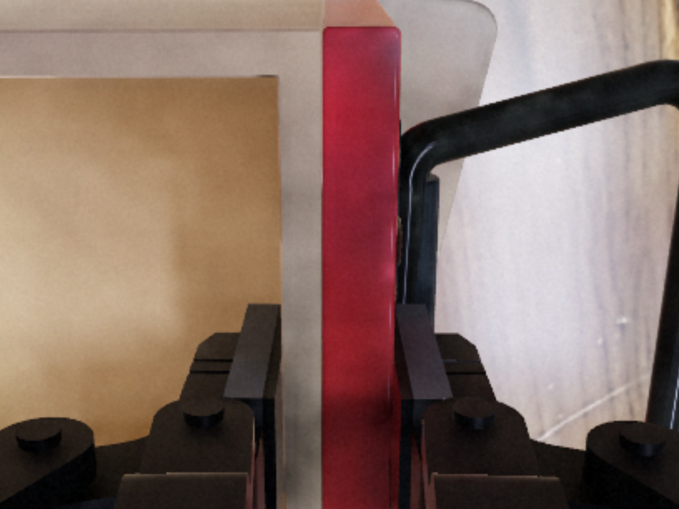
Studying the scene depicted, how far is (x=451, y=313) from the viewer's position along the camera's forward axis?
0.35 meters

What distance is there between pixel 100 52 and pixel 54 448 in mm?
47

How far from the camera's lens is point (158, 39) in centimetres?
11.5

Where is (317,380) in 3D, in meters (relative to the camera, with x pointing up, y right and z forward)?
(-0.017, -0.003, 0.129)

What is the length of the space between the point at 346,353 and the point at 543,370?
0.798 ft

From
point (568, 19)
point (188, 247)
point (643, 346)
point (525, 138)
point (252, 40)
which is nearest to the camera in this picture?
point (252, 40)

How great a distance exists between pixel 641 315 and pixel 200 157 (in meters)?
0.20

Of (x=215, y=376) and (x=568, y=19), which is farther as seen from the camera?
(x=568, y=19)

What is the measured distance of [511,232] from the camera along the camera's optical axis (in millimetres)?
342

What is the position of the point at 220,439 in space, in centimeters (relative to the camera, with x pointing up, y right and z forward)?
(-2.1, -1.4, 11.0)

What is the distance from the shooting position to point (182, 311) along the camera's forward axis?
0.22 metres

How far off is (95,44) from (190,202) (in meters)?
0.10

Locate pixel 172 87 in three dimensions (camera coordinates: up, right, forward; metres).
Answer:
(0.035, -0.035, 0.203)

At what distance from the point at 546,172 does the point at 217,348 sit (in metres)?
0.21

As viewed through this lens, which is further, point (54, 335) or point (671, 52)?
point (671, 52)

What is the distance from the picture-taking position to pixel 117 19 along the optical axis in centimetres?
13.0

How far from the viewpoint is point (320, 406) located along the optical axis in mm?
131

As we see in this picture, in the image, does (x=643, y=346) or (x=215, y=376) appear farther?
(x=643, y=346)

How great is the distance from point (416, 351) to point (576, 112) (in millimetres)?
55

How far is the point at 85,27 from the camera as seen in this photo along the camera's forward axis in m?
0.12

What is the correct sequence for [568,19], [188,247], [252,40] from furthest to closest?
[568,19] > [188,247] > [252,40]

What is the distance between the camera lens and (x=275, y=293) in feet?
0.71

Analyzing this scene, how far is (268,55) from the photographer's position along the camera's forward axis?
0.12m
